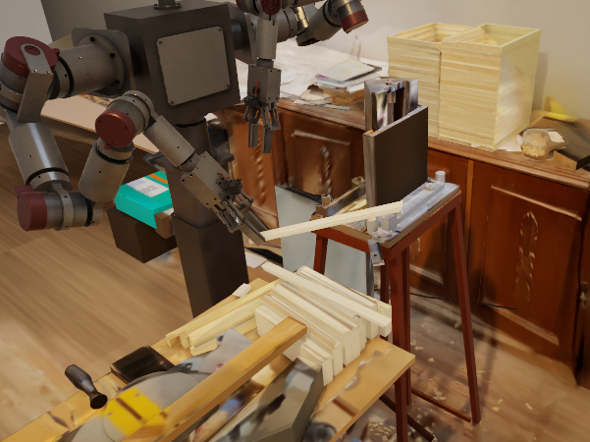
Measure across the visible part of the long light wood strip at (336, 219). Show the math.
Physical size ~ 30.9 cm
Endpoints: (263, 236), (402, 205)
Apparent size = sqrt((402 - 263)**2 + (236 - 205)**2) = 142 px
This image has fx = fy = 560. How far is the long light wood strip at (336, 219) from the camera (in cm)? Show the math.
Distance from the camera = focal length * physical size / apparent size = 560 * 30.9 / 142 = 121.9 cm
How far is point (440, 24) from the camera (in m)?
2.282
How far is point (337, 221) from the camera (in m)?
1.155
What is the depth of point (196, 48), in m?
1.481
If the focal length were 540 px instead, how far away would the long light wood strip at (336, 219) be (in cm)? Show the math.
Distance from the camera = focal length * physical size / apparent size = 540 * 30.9 / 142 = 117.5 cm
